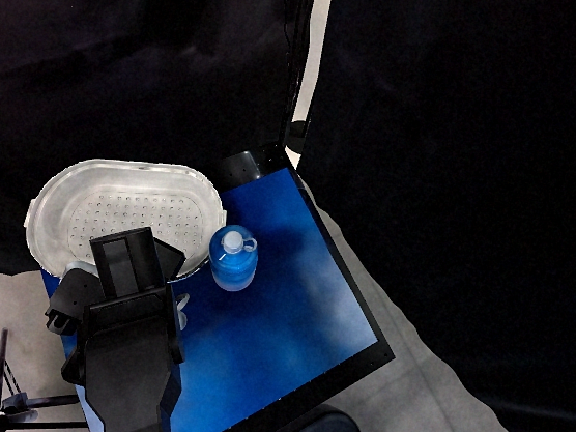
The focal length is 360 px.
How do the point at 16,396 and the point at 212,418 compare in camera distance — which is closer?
the point at 212,418

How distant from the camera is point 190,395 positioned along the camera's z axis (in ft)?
1.98

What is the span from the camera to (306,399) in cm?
62.3

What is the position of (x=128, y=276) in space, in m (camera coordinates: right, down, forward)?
(-0.146, 0.055, 0.344)

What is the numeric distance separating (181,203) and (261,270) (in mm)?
202

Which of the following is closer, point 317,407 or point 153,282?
point 153,282

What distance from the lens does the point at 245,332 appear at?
2.127 ft

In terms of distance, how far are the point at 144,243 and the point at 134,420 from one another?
0.15 metres

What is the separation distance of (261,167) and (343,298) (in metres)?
0.32

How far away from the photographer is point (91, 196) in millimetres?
698

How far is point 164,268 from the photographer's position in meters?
0.48

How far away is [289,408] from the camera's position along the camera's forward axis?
2.016 feet

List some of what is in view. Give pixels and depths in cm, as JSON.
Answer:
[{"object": "blue water bottle", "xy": [231, 282], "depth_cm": 57.0}]

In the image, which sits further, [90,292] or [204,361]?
[204,361]

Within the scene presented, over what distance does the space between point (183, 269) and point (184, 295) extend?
13.6 centimetres

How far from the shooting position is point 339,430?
1068 mm

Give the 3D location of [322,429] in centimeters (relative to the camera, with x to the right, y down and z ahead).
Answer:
(10.2, 62.4, 106.4)

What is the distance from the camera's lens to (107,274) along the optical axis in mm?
352
